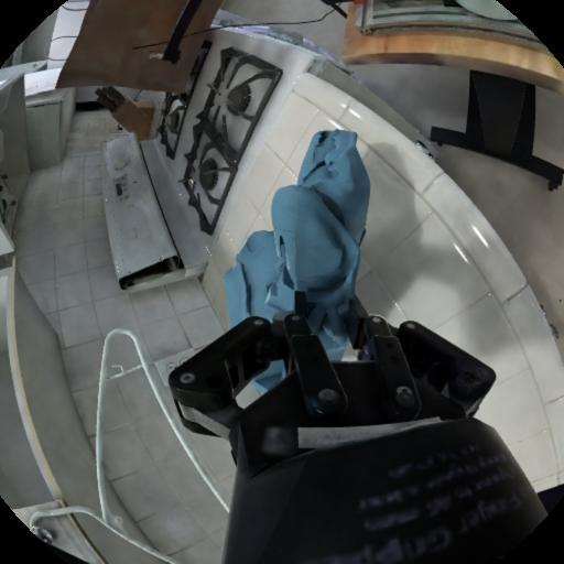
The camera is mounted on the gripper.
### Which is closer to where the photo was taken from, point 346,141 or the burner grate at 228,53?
point 346,141

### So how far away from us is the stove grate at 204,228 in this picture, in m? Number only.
0.626

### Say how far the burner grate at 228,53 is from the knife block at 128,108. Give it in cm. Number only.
72.2

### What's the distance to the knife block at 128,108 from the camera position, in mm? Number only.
758

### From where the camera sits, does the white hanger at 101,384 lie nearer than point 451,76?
yes

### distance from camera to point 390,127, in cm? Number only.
23.9

